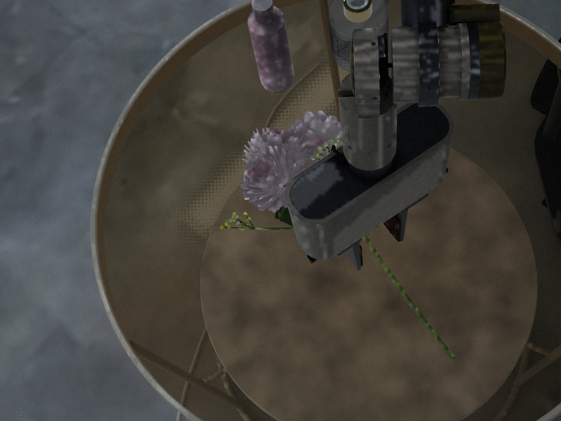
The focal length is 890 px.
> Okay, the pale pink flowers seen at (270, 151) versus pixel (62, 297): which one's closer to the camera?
pale pink flowers seen at (270, 151)
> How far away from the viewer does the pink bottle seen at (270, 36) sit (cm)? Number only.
94
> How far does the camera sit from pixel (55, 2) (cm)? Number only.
175
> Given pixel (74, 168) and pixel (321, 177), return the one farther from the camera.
pixel (74, 168)
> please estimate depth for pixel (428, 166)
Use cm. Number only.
74
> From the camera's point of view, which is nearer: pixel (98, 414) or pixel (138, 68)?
pixel (98, 414)
